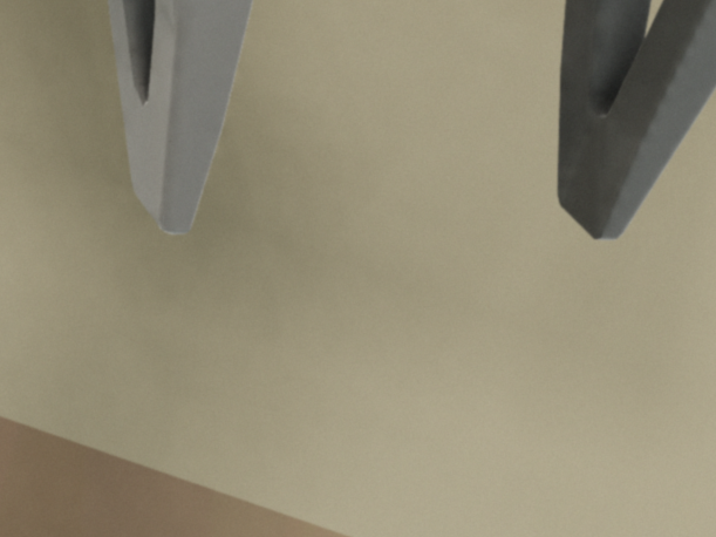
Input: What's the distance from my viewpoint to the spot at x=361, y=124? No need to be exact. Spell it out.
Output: Four feet
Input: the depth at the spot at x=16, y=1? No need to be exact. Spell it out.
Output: Four feet
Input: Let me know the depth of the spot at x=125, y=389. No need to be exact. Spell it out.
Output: Four feet
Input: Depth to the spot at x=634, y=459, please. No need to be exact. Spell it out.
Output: Four feet
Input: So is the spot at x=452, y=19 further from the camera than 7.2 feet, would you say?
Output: No
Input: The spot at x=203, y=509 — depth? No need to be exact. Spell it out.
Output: Four feet
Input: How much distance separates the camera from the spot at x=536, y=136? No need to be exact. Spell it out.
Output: Four feet
